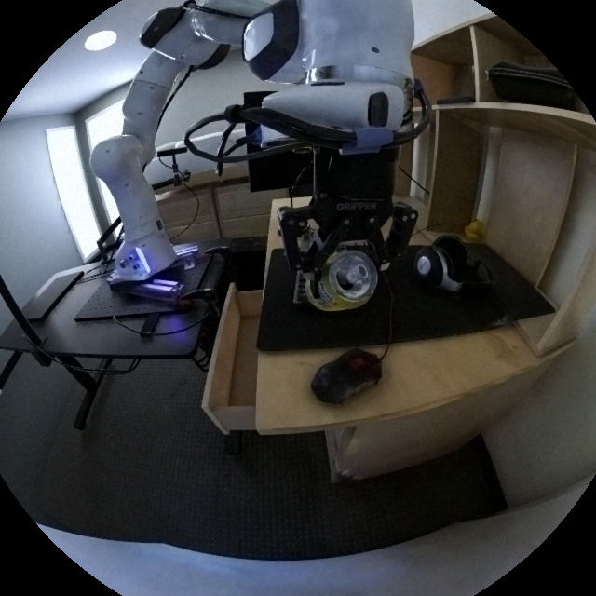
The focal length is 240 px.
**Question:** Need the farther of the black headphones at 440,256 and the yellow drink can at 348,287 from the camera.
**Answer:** The black headphones

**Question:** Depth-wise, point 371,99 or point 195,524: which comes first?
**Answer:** Point 371,99

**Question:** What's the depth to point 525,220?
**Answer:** 47.3 cm

